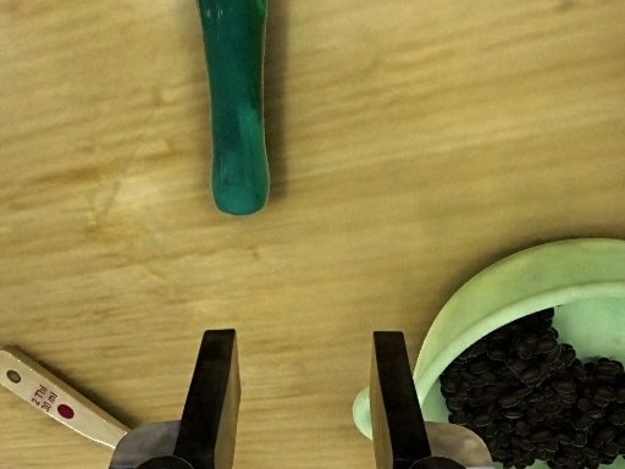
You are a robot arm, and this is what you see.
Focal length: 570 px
the teal green rod at (233, 50) range from camera ... 205mm
the dark bean at (601, 385) depth (from camera) ... 258mm
the beige spoon at (49, 390) camera depth ... 327mm
3D distance between the dark bean at (601, 385) and the beige spoon at (49, 390) ... 289mm
depth at the spot at (187, 75) ... 237mm
range offset the spot at (182, 407) behind the spot at (368, 122) ... 96mm
